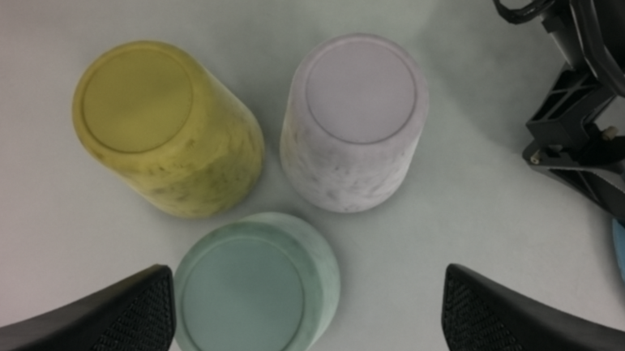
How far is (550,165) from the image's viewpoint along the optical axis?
0.198m

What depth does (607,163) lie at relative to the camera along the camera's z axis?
6.70 inches

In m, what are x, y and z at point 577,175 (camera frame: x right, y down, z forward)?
(0.143, 0.000, 0.210)

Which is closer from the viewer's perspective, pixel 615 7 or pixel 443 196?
pixel 615 7

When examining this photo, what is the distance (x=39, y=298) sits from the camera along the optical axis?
8.70 inches

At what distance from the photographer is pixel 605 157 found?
17.4 centimetres

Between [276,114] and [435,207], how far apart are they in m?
0.112

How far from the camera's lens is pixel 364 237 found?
226 mm

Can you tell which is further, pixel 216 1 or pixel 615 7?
pixel 216 1

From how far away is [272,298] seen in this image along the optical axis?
5.49 inches

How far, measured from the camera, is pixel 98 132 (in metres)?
0.152

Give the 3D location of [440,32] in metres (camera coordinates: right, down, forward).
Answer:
(0.084, -0.094, 0.252)

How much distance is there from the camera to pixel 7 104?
0.244 m

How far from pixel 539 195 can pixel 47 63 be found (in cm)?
31.9

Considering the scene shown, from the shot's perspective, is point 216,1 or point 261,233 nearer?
point 261,233

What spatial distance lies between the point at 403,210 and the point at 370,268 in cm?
3.9

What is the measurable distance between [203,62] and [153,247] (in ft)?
0.393
